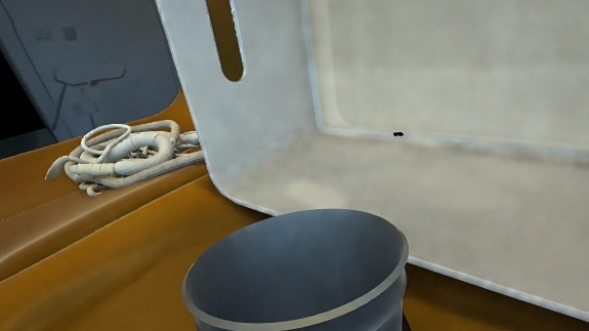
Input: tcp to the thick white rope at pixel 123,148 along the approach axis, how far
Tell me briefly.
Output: 0.300 m forward.
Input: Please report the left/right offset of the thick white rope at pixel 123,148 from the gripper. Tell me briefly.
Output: Looks like 0.270 m to the left.
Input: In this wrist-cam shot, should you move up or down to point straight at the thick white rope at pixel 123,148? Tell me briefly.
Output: Up in the wrist-cam view.
